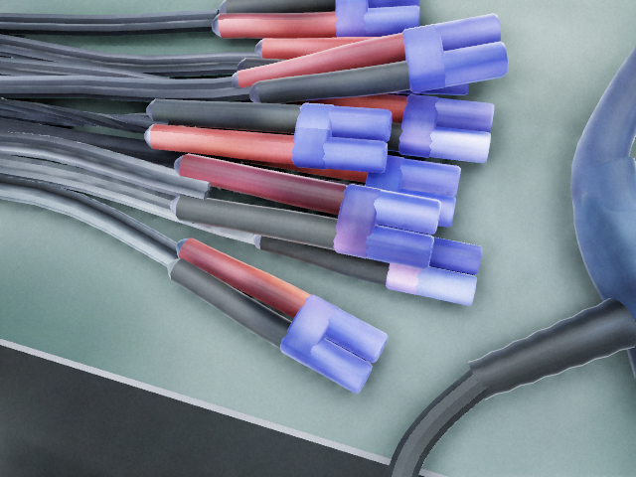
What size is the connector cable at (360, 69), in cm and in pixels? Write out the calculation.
Actual size ≈ 6.8 cm
Edges: (250, 89), (503, 44)
Apparent size = sqrt((503 - 250)^2 + (89 - 44)^2) = 257 px
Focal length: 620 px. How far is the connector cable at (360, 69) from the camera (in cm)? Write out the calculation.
Distance from the camera = focal length * actual size / apparent size = 620 * 6.8 / 257 = 16.4 cm
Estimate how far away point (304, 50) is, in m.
0.180
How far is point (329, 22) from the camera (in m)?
0.180
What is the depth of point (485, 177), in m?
0.170
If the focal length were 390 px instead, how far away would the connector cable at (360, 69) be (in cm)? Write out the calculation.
Distance from the camera = focal length * actual size / apparent size = 390 * 6.8 / 257 = 10.3 cm
